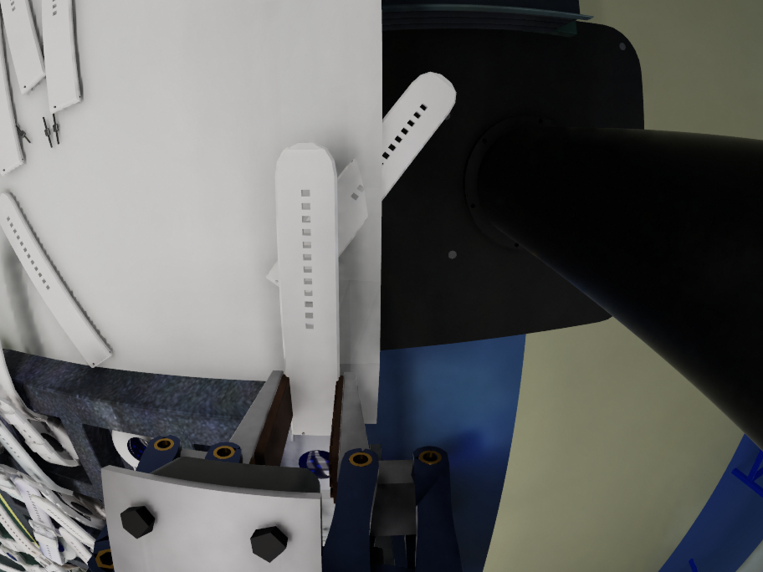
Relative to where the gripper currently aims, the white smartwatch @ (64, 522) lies 187 millimetres left and 132 millimetres down.
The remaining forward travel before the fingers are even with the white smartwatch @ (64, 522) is 5 millimetres.
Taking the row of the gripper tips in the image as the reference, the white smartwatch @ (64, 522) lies below it.
